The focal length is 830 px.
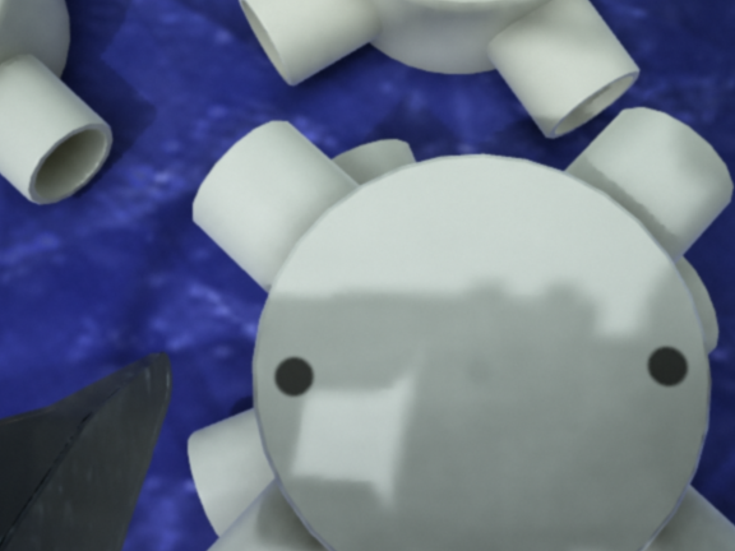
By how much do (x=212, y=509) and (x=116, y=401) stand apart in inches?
2.63

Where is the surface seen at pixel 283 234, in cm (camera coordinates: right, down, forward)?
(-1.4, -0.7, 13.6)

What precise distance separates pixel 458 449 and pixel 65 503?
0.055 meters

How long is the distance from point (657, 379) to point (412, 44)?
0.347ft

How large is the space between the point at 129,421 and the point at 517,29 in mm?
122

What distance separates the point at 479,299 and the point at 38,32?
130mm

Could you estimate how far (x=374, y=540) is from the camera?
0.382ft

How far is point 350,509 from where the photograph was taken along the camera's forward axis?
117 mm

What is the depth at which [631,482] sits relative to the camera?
4.61 inches

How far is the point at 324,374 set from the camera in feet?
0.397

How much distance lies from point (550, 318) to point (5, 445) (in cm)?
7.4

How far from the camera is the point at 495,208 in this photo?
125 mm

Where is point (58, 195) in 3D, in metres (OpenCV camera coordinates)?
(-0.073, -0.019, 0.196)

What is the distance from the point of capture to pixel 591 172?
0.457 ft

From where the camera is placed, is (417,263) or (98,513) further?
(417,263)

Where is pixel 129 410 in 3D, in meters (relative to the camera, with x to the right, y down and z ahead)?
(-0.031, 0.018, 0.109)

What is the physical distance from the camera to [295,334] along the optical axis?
4.82 inches

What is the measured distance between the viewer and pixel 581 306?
0.122 m

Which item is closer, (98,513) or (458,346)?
(98,513)

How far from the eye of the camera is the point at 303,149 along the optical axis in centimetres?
14.2
